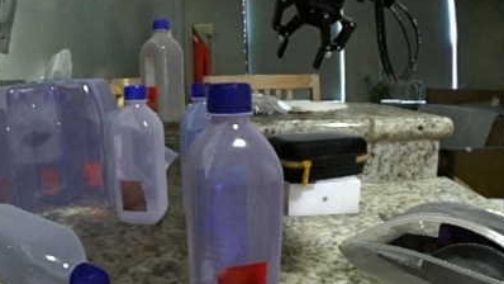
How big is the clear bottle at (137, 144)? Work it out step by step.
Physical size: about 18.0 cm
Edges: (134, 85), (142, 224)
Apparent size = sqrt((142 - 134)^2 + (224 - 85)^2) = 139 px
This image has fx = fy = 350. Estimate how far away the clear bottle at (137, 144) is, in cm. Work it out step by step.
Depth = focal length * physical size / apparent size = 350 * 18.0 / 139 = 45.3 cm
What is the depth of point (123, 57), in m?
2.206
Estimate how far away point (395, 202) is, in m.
0.476
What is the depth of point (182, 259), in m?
0.348
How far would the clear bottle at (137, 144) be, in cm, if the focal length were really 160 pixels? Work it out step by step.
Depth = focal length * physical size / apparent size = 160 * 18.0 / 139 = 20.7 cm
